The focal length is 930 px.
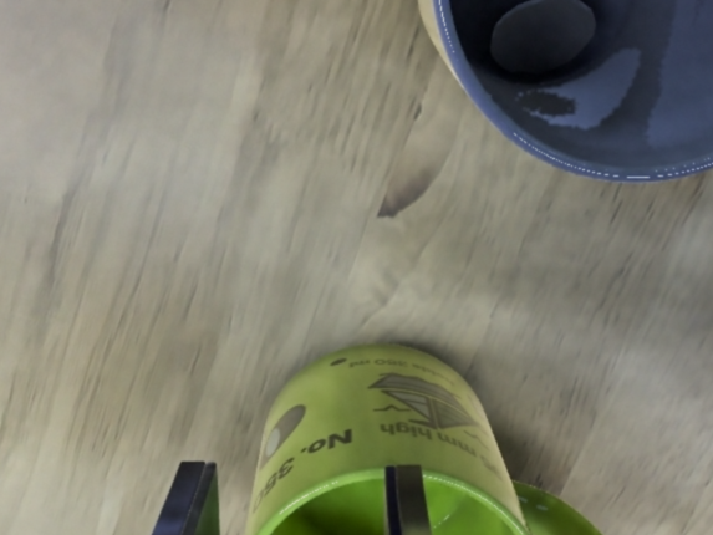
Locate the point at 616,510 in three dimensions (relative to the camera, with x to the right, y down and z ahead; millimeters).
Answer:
(98, 92, 353)

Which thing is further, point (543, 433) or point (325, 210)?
point (543, 433)

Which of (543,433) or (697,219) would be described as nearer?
(697,219)

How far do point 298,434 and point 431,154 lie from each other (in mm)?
104

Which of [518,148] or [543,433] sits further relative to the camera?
[543,433]

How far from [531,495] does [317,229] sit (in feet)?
0.394

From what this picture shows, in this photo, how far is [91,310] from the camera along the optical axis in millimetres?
326

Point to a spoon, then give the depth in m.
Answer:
(531,23), 0.273 m

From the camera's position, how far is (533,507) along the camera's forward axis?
329 millimetres

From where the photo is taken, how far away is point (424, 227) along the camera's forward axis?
0.321 meters

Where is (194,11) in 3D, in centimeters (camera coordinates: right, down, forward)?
(-5.2, -8.2, 30.0)

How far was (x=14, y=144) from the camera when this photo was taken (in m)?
0.310

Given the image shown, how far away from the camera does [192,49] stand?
303 mm

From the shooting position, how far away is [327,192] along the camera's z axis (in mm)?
317

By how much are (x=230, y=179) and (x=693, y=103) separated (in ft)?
0.512

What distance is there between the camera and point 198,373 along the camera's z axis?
1.095ft

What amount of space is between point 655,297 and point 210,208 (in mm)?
159

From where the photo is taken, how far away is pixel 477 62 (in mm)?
290
